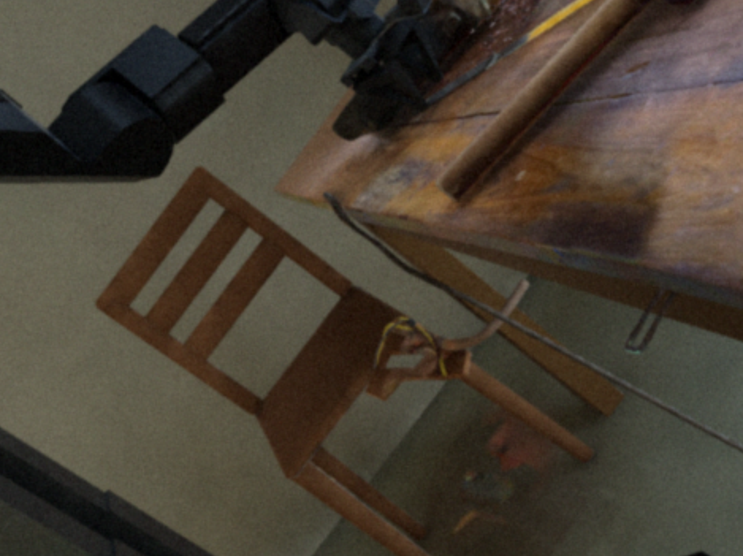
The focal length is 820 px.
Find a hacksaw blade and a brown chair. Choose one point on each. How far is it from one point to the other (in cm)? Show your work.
Hacksaw blade: pixel (455, 83), depth ≈ 95.6 cm
Brown chair: pixel (338, 355), depth ≈ 157.0 cm
Difference across the image ≈ 37.5 cm
Depth difference = 157.0 − 95.6 = 61.4 cm
Total distance = √(difference across the image² + depth difference²) = √(37.5² + 61.4²) = 71.9 cm
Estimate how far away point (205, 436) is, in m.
2.112
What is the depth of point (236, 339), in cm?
208.1
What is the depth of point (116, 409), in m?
2.060
